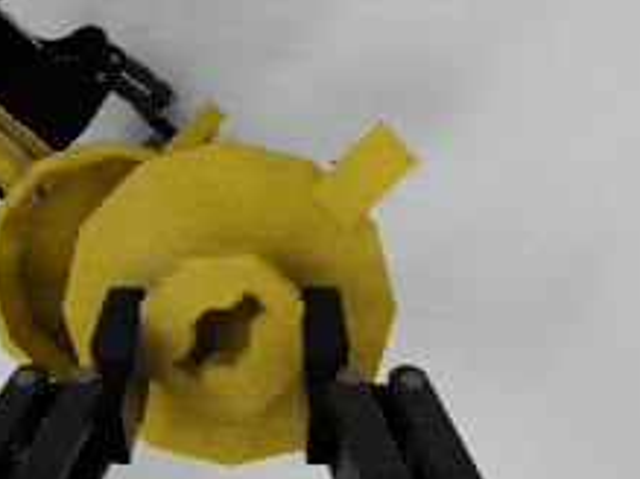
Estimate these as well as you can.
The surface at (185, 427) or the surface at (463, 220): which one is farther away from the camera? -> the surface at (463, 220)
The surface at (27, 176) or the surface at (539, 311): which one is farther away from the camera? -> the surface at (539, 311)
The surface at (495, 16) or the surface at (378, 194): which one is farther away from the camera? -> the surface at (495, 16)
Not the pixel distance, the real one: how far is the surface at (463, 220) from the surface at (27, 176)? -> 26.3 cm
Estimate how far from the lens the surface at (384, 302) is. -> 15.2 cm
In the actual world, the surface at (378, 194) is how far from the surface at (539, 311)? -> 27.6 cm
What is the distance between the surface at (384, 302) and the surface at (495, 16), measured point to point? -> 27.8 cm
